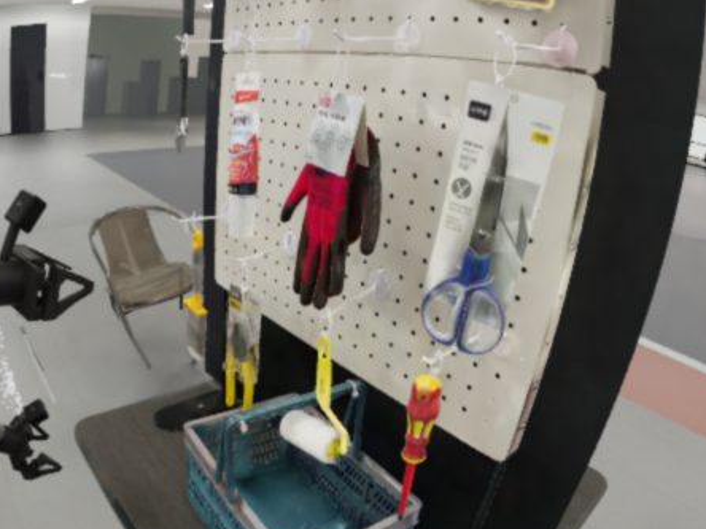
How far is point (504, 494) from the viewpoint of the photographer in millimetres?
585

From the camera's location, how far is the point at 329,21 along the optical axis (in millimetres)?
591

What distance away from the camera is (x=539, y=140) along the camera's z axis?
354mm

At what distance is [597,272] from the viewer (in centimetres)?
46.7

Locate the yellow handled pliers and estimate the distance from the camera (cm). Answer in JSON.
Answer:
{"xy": [244, 366], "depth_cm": 69.8}

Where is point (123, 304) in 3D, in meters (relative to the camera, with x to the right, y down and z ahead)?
(-1.059, 0.184, 2.226)

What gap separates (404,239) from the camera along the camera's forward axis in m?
0.570

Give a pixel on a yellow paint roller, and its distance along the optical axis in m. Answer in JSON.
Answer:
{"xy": [302, 432], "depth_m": 0.588}

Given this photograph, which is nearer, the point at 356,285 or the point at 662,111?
the point at 662,111

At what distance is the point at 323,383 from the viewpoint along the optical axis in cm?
57.9

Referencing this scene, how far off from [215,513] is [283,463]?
0.211 meters

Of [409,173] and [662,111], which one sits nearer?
[662,111]

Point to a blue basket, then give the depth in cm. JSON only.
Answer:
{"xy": [242, 512], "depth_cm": 56.2}

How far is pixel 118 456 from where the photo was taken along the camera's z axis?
79.6 cm

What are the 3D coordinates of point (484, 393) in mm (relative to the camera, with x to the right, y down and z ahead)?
(140, 135, 525)

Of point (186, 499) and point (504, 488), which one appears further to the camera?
point (186, 499)

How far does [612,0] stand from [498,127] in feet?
0.564

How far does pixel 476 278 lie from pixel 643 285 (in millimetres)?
178

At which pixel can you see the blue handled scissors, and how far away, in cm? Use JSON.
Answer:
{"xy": [501, 134], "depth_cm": 36.7}

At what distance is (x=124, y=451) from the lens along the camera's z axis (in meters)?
0.810

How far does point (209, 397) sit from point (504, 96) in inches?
33.45
